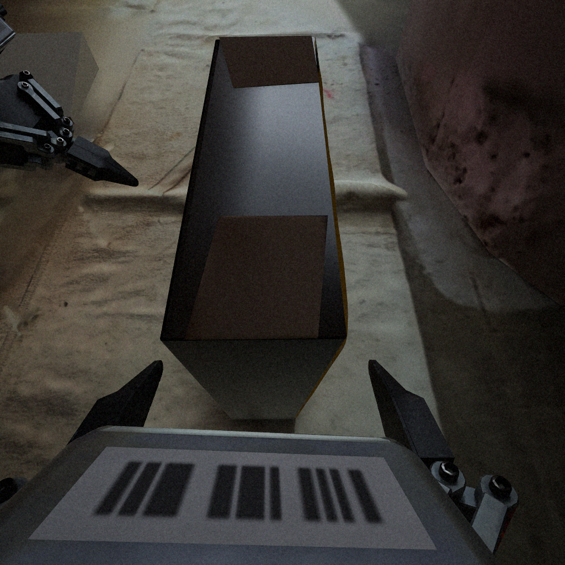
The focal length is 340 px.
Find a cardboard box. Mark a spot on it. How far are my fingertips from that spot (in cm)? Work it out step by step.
Where the fingertips would meet: pixel (266, 349), depth ~ 17.5 cm
Cardboard box: pixel (240, 277), depth ~ 17.3 cm
Ahead = object depth - fingertip depth = 17.3 - 17.5 = -0.2 cm
Right of the fingertips ~ -1.3 cm
Down from the fingertips ~ -3.7 cm
Straight-line distance = sqrt(ahead**2 + right**2 + down**2) = sqrt((-0.2)**2 + (-1.3)**2 + (-3.7)**2) = 3.9 cm
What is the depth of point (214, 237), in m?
0.186
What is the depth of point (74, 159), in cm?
29.8
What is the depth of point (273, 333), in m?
0.157
